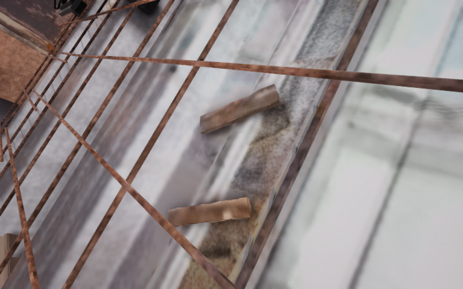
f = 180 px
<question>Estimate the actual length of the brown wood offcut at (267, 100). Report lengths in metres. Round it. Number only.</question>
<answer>0.11</answer>
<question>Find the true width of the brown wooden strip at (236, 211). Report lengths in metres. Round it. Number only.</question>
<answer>0.02</answer>
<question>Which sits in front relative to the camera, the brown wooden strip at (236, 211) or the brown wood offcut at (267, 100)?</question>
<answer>brown wooden strip</answer>
